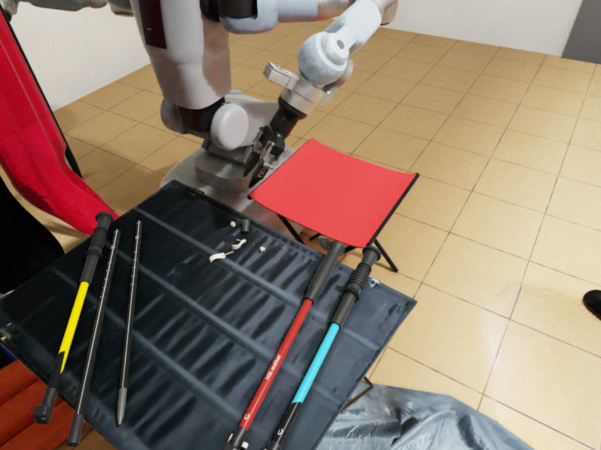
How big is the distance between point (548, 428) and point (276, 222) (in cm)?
100.3

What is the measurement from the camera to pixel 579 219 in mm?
1764

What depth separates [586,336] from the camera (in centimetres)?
137.4

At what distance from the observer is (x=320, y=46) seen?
2.664 ft

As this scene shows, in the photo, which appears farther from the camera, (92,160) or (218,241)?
(92,160)

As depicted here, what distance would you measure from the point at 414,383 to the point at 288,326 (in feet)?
2.035

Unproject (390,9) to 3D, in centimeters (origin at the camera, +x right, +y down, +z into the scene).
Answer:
(21.9, -52.7, 105.7)

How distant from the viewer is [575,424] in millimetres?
1181

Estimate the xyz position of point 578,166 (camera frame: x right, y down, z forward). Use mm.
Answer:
(1298, -274, 2022)

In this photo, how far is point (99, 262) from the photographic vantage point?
1007mm

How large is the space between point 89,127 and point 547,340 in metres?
2.470

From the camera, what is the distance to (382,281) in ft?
5.154

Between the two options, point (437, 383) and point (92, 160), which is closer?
point (437, 383)

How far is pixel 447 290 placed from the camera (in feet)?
5.023

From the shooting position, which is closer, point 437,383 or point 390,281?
point 437,383

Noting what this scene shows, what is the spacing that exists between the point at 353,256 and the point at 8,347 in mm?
1130

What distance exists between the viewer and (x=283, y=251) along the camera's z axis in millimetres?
1009
